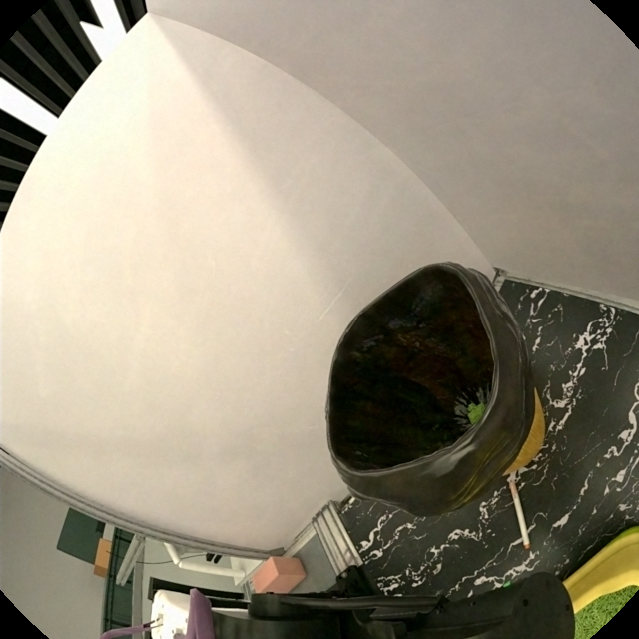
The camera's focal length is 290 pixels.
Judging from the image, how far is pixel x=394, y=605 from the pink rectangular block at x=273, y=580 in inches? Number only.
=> 27.6
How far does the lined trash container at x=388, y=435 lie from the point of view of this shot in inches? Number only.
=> 15.9
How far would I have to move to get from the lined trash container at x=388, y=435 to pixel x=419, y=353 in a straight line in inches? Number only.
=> 5.9
